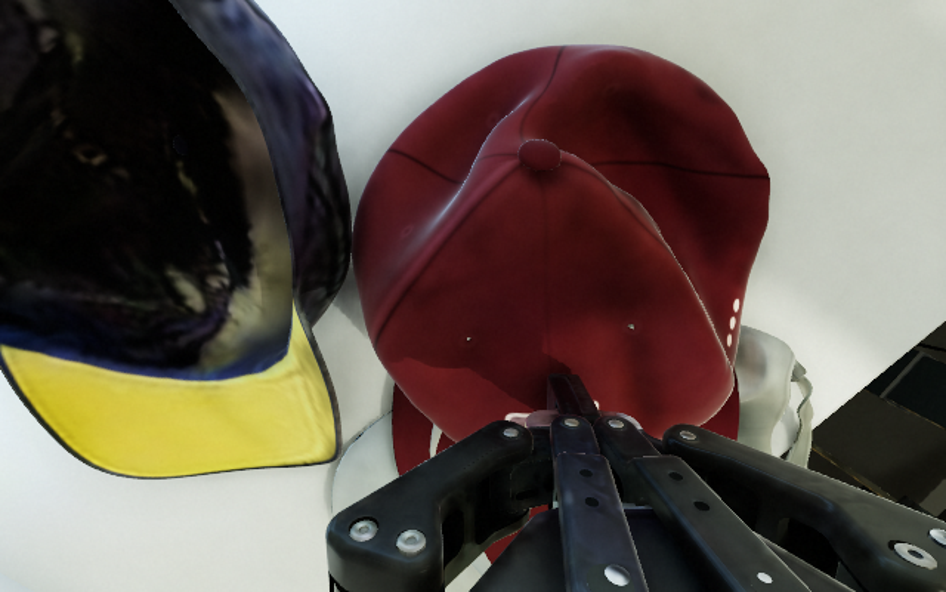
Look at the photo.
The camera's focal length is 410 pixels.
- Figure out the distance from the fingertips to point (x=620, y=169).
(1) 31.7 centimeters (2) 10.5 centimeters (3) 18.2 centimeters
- 2
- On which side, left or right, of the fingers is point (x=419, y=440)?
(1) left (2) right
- 1
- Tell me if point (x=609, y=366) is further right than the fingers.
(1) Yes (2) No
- 1
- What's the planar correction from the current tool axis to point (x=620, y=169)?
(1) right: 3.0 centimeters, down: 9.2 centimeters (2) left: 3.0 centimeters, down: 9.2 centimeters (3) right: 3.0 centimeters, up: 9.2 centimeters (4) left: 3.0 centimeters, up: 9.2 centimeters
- 3
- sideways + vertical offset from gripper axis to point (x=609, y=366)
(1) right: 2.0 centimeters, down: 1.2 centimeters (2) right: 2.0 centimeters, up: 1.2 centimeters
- 2
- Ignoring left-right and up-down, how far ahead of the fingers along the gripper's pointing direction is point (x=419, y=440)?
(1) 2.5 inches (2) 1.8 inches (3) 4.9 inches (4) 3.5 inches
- 1
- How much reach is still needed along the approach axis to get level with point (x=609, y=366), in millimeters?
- 5 millimeters
